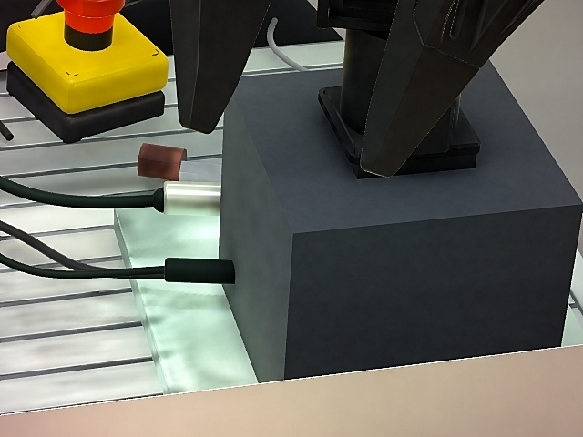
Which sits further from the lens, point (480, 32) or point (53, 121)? Point (53, 121)
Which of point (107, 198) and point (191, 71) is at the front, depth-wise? Point (191, 71)
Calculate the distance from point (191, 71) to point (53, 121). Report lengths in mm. Approximately 699 mm
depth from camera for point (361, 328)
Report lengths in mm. Approximately 945 mm
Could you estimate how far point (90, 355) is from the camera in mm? Approximately 1046 mm
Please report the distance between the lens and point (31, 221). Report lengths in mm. Approximately 1141 mm
